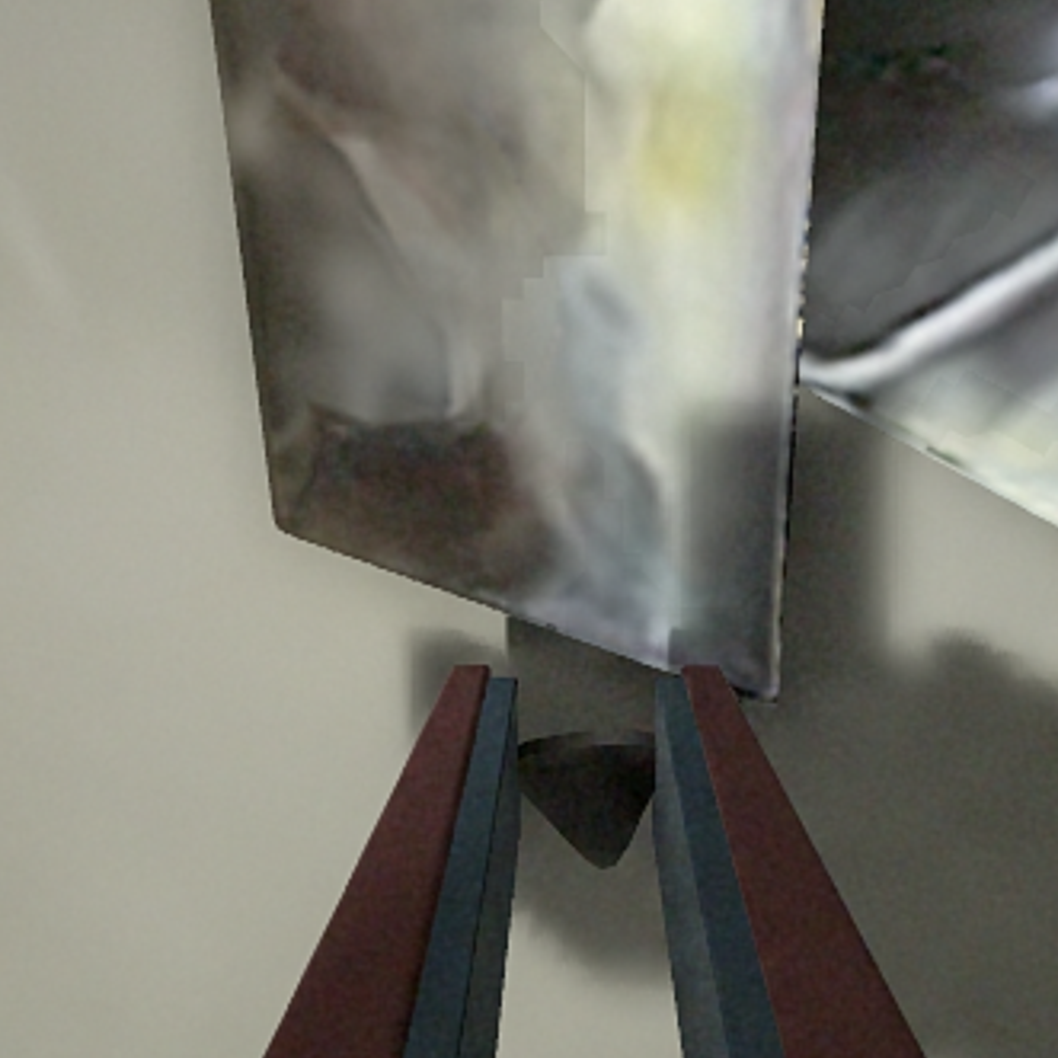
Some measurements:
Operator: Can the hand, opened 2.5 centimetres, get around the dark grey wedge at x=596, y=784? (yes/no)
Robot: yes
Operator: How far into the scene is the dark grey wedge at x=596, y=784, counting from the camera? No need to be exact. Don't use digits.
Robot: eight centimetres
